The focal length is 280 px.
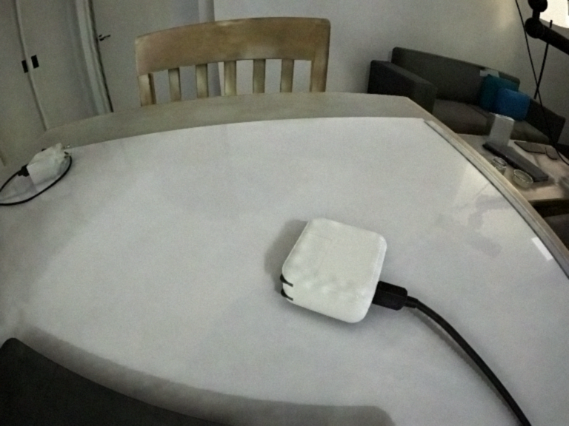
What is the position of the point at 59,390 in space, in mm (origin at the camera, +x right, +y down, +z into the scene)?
(-103, 81, 78)

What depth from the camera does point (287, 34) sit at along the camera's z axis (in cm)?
49.9

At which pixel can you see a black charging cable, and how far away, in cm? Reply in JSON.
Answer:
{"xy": [515, 409], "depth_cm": 7.5}

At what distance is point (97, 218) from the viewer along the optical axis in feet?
0.642

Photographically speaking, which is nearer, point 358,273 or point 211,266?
point 358,273

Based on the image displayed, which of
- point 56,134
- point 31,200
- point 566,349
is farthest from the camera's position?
point 56,134

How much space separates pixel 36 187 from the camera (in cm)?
23.8

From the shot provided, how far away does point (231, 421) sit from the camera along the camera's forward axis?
3.67 inches

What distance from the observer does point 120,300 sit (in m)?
0.139

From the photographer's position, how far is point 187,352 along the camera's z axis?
11.8 centimetres

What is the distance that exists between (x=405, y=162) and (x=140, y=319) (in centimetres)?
25.5

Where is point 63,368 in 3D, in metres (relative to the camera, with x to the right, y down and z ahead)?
(-0.105, 0.074, 0.087)

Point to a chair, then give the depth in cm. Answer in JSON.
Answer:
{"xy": [166, 49], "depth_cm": 49.7}

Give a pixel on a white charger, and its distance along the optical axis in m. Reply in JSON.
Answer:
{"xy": [341, 288], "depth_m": 0.115}

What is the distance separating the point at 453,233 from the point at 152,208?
0.229 meters

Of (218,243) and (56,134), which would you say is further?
(56,134)

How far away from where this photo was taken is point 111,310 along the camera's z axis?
0.133m

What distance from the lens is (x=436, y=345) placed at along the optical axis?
0.378ft

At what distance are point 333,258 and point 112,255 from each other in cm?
14.7

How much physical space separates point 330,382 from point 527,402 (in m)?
0.110
